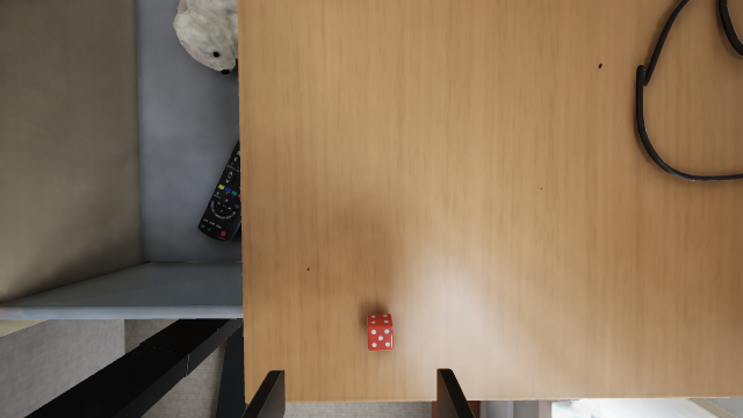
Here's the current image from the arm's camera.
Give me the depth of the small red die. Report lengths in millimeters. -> 147
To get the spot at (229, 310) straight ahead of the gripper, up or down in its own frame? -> down
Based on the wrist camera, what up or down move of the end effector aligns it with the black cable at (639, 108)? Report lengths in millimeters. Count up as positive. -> +144
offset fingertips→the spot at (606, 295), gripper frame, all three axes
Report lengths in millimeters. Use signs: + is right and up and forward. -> (+159, +24, +43)
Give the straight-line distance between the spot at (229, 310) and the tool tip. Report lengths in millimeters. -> 179
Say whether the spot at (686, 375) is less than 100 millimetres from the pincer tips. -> no
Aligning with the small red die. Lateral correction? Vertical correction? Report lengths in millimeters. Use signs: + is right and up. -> (+13, +3)
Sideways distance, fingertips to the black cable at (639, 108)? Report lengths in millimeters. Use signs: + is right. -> +174
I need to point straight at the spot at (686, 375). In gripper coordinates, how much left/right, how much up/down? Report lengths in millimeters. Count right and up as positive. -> (+213, -30)
